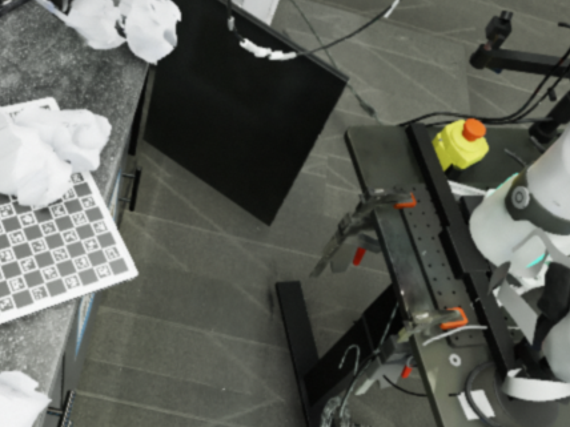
In this image, the depth of the crumpled white paper at (87, 21) is roughly 0.846 m.
In this image, the depth of the spot at (470, 241) is roughly 1.100 m.
In this image, the depth of the spot at (328, 413) is roughly 1.371 m.
In this image, the depth of the spot at (48, 224) is roughly 0.788 m.
